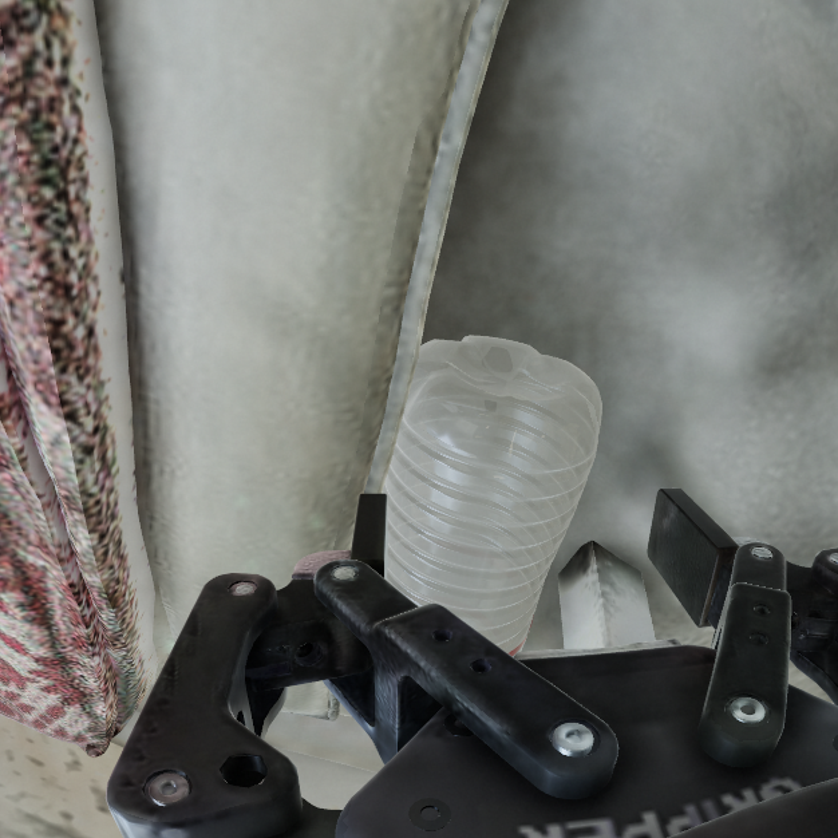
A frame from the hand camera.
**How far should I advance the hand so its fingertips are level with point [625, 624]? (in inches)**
1.4

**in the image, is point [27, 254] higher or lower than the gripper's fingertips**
Higher.

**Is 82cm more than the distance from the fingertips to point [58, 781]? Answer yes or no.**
Yes.

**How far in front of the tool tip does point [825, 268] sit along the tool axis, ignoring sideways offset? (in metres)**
0.008

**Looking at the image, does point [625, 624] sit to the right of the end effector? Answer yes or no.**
Yes.

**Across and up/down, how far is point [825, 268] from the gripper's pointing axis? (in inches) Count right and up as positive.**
(3.9, 2.9)

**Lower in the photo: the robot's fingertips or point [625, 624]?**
Point [625, 624].

